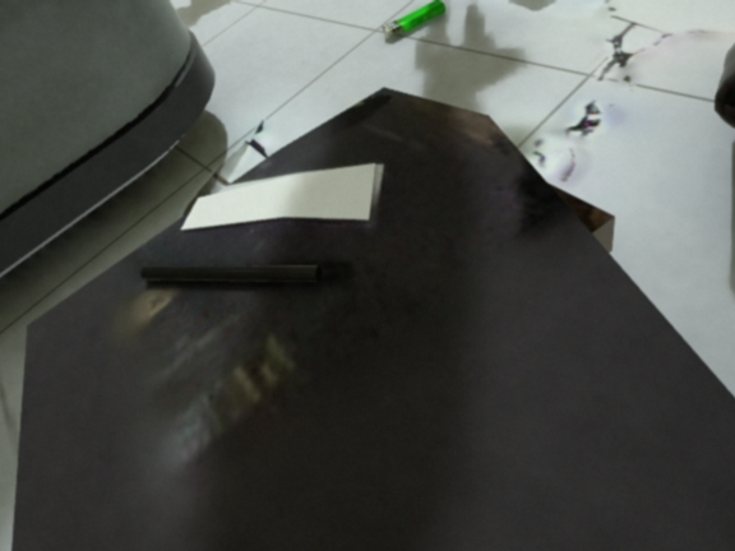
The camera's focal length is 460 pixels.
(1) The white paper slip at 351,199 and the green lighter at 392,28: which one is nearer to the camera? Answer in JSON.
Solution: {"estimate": "white paper slip"}
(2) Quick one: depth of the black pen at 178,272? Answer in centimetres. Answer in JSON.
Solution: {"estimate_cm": 27.8}
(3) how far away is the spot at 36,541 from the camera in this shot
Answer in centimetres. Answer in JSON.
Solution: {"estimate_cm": 20.8}
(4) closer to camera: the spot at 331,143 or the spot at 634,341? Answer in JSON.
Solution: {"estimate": "spot at 634,341"}
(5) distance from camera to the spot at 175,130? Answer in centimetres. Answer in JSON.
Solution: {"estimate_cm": 47.9}
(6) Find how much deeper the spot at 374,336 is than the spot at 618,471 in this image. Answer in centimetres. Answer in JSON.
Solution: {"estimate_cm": 5.8}
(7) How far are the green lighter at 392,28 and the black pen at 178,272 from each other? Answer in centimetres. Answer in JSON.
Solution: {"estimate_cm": 46.8}
